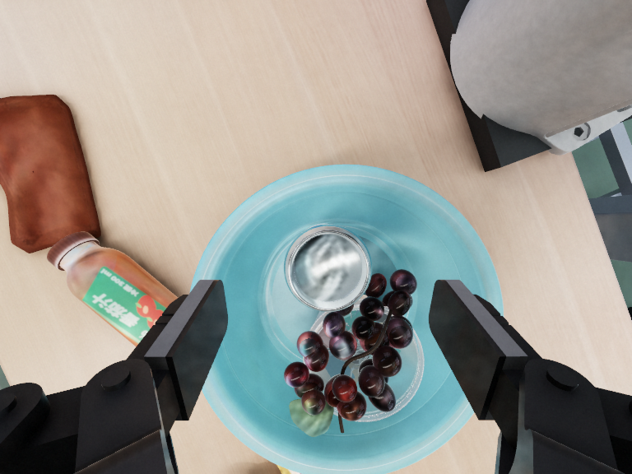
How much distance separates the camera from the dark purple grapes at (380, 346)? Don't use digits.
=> one hundred ninety-six millimetres
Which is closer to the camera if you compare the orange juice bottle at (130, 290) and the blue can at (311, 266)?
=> the blue can
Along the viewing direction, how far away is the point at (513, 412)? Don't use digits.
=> sixty-four millimetres
